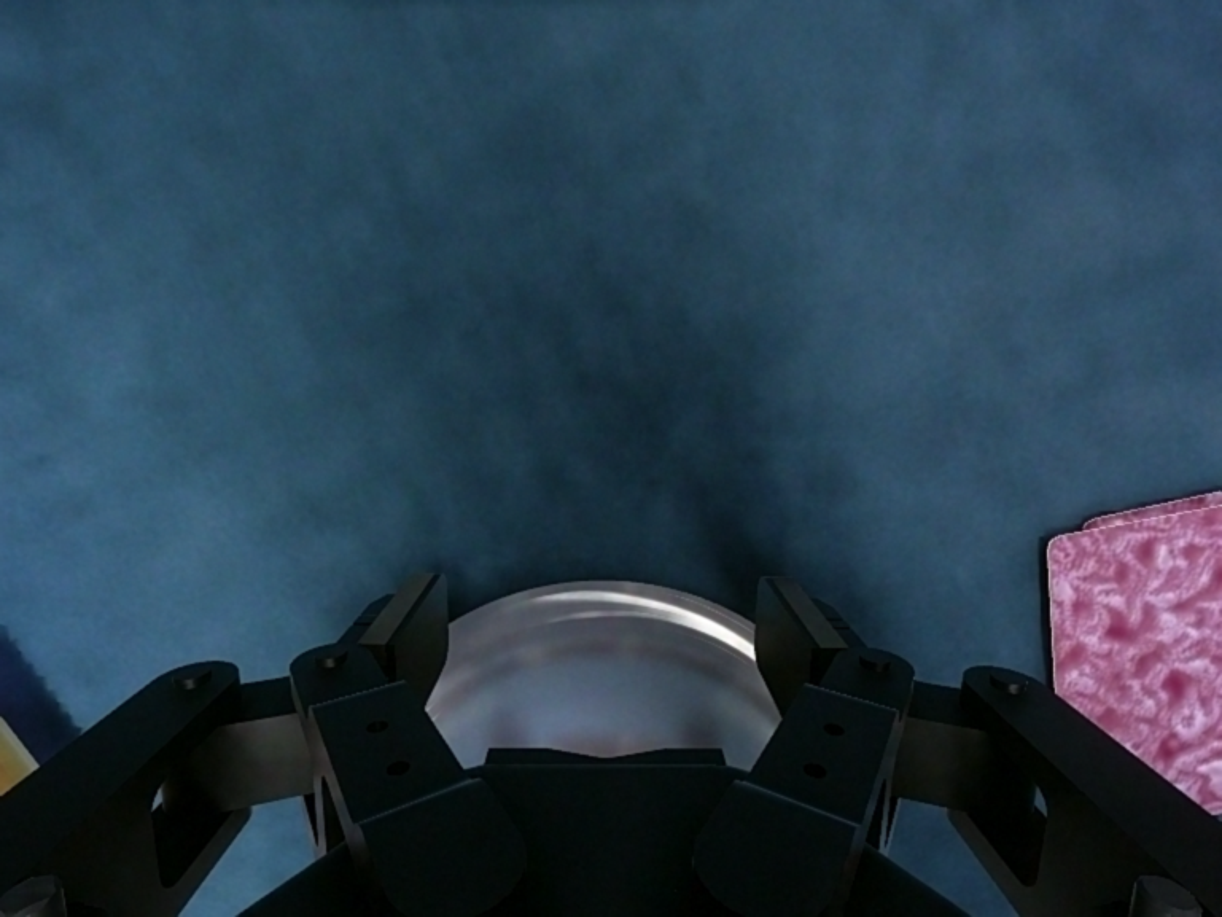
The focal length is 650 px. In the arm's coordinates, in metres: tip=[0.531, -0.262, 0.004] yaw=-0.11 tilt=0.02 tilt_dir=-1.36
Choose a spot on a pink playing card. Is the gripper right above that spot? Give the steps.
Pink playing card: pixel (1136, 515)
Going straight down, the gripper lands at: (602, 601)
Error right in the image ≈ 0.127 m
Error up in the image ≈ 0.023 m
Image right, in the arm's axes = (cos(yaw), sin(yaw)) = (cos(-0.11), sin(-0.11)) = (0.994, -0.110)
Image up, in the arm's axes = (-sin(yaw), cos(yaw)) = (0.110, 0.994)
Move = error right × image right + error up × image up = 0.127 × (0.994, -0.110) + 0.023 × (0.110, 0.994) = (0.129, 0.009) m
Target = tip + move = (0.531, -0.262) + (0.129, 0.009) = (0.660, -0.253) m
Length of the move = √(0.129² + 0.009²) = 0.129 m
Lined up (within 0.02 m)? 0.129 ≥ 0.02, so no
